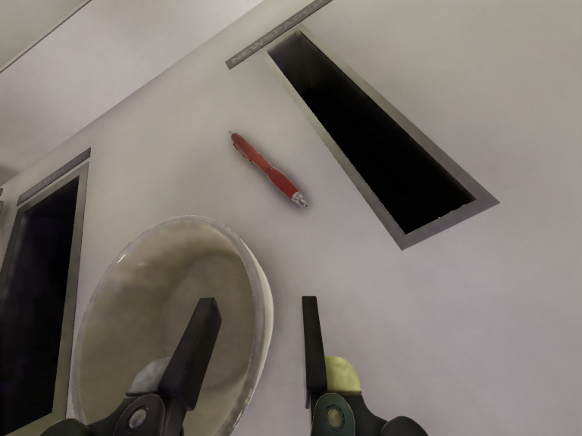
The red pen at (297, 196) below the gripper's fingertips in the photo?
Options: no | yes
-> no
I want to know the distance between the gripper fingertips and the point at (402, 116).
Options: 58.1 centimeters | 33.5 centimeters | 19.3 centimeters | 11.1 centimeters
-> 19.3 centimeters
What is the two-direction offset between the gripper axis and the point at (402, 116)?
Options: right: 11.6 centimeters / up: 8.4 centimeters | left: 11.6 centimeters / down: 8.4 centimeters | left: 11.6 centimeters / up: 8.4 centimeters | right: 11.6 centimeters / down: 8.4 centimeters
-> right: 11.6 centimeters / up: 8.4 centimeters
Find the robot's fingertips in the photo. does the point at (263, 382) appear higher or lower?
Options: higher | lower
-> lower
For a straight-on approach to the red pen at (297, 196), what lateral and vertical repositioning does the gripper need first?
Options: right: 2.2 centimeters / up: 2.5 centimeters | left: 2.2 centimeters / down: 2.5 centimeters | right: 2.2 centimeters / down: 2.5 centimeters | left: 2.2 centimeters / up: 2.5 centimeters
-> right: 2.2 centimeters / up: 2.5 centimeters
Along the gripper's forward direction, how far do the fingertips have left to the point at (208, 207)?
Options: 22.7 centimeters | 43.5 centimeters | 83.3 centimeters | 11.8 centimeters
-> 11.8 centimeters
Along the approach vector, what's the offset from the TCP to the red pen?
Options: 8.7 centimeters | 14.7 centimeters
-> 8.7 centimeters
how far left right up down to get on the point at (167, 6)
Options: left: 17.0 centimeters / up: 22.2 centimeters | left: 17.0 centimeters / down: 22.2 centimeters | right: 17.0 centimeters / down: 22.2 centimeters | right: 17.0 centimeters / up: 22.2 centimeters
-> left: 17.0 centimeters / up: 22.2 centimeters
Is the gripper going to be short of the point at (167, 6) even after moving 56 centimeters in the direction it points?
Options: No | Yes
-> No
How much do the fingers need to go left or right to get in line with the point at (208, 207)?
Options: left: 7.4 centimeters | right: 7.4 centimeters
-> left: 7.4 centimeters
